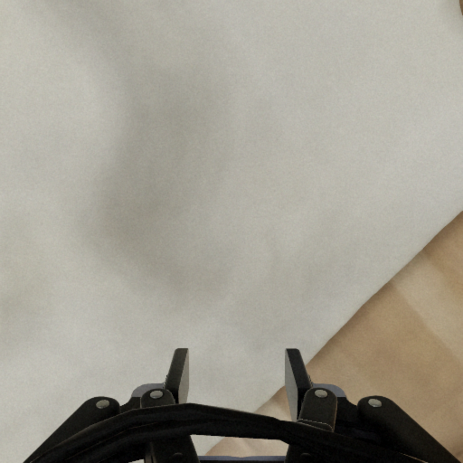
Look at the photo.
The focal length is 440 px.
[INFO] point (194, 142) lateral offset from jaws: 21 millimeters left.
[INFO] fingertips → point (411, 58): 170 millimeters.
[INFO] point (325, 127) forward offset from the fingertips along the gripper's pointing direction: 39 millimeters.
[INFO] point (325, 127) lateral displacement from the jaws: 45 millimeters right.
[INFO] point (194, 142) offset from the fingertips along pointing direction: 26 millimeters.
